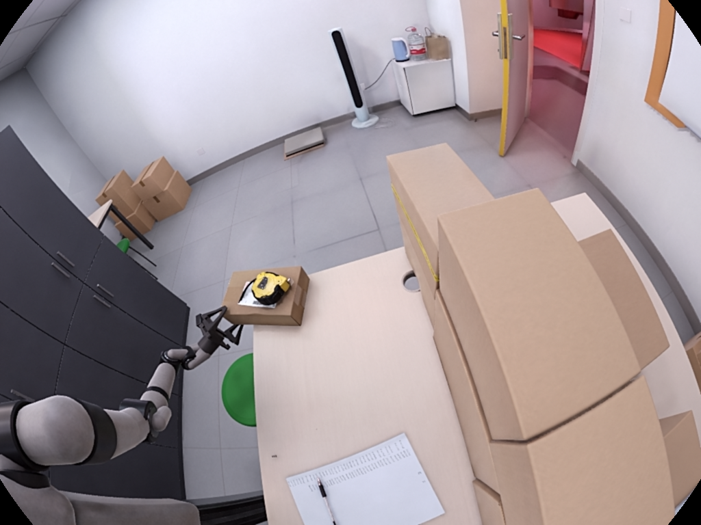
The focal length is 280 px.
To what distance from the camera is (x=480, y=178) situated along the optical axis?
6.283 feet

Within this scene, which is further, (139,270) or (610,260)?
(139,270)

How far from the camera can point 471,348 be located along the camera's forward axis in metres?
0.329

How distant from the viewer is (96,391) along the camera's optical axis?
0.876m

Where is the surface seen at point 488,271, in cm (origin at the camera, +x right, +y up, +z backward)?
(14.0, -0.9, -26.4)

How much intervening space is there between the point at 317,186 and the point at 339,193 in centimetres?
25.0

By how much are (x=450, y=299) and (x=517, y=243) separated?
5.65 inches

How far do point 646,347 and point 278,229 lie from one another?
7.169 ft

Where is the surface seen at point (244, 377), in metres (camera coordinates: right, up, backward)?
(-0.412, -0.449, -0.992)

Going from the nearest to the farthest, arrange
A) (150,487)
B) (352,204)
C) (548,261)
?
(548,261), (150,487), (352,204)

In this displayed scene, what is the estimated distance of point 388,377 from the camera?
61.1cm

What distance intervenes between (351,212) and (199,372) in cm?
153.2

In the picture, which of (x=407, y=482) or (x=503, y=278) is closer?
(x=503, y=278)

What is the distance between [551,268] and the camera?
245 millimetres

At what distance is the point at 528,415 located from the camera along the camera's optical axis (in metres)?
0.186

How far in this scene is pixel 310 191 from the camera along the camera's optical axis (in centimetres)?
231.5

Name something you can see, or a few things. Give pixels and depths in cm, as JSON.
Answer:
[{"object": "box", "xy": [540, 282], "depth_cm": 24.2}, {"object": "yellow tape measure", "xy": [276, 286], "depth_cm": 70.9}]

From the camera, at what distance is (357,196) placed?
6.948 feet
